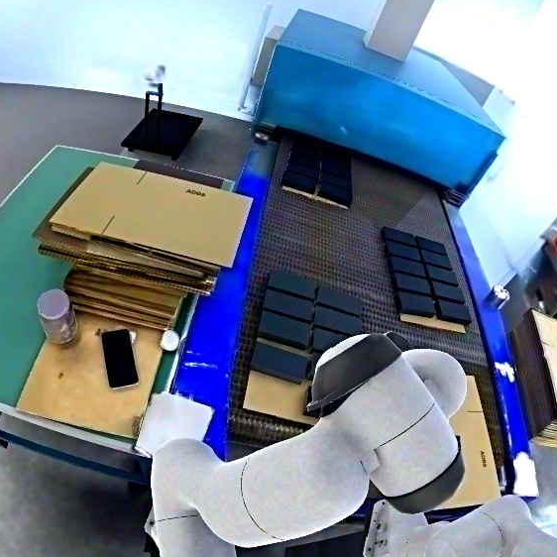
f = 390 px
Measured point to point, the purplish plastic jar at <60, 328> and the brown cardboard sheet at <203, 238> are 43 cm apart.
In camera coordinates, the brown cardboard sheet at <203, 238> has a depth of 97 cm.
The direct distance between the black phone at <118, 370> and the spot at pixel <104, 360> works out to 5 cm.
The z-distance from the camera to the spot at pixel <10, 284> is 100 cm.
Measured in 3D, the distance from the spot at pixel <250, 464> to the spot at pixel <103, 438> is 61 cm.
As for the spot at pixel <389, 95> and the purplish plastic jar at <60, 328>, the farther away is the spot at pixel <389, 95>.
